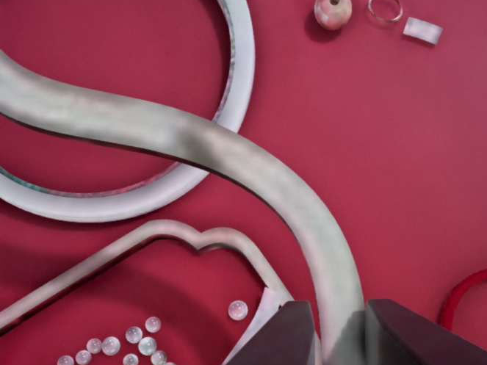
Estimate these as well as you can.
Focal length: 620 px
What's the left-right, up-down, front-back correction to get the jaws on the bead seen at <338, 8>?
right: 8 millimetres; up: 55 millimetres; forward: 78 millimetres
